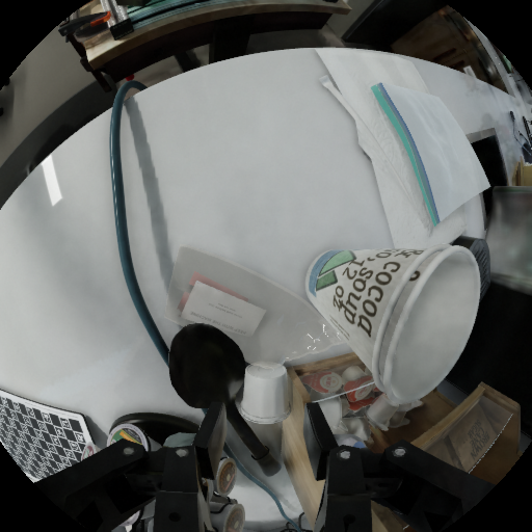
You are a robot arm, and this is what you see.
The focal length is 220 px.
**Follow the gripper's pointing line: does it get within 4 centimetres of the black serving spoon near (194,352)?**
no

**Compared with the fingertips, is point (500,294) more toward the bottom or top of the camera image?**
top

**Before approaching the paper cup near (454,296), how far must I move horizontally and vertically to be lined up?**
right: 12.6 centimetres, then up: 5.9 centimetres

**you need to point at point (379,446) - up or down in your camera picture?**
down

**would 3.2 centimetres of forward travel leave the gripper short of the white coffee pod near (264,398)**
yes

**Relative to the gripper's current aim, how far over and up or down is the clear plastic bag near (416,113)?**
right: 17.4 centimetres, then up: 25.9 centimetres

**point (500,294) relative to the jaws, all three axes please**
right: 38.8 centimetres, then up: 3.9 centimetres, then forward: 11.2 centimetres

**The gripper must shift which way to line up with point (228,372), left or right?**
left

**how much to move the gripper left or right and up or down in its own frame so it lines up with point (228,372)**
left: 3.5 centimetres, then down: 1.5 centimetres

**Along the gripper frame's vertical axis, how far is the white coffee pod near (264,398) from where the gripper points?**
down: 2.7 centimetres

